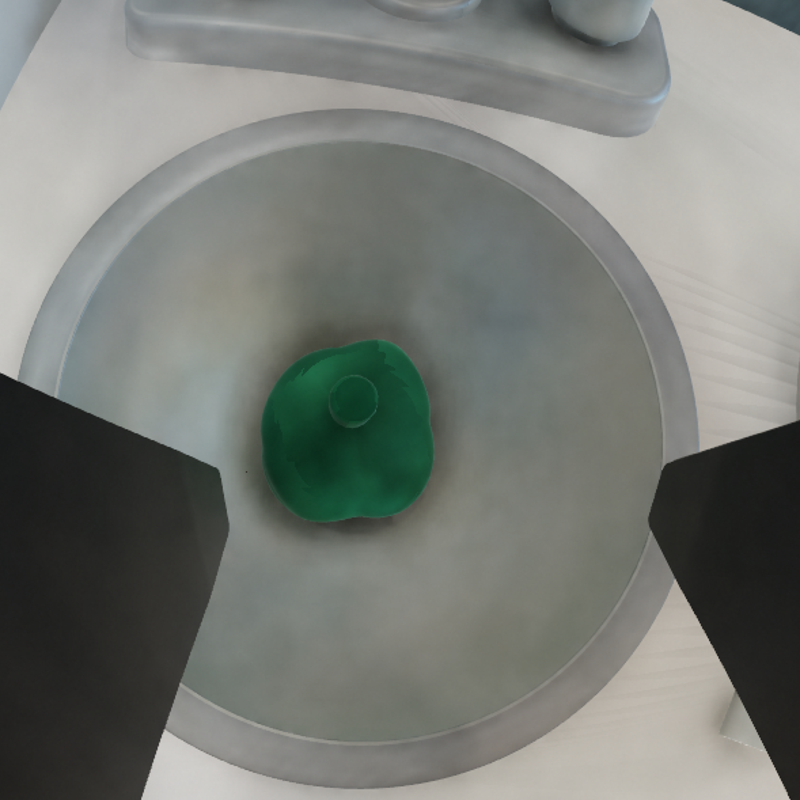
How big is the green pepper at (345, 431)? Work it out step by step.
Actual size ≈ 4.6 cm
Edges: (260, 441), (430, 422)
Size in the image = √((430 − 260)² + (441 − 422)²) = 171 px
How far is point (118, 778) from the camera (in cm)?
4.7
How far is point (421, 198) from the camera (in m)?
0.167
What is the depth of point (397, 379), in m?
0.163
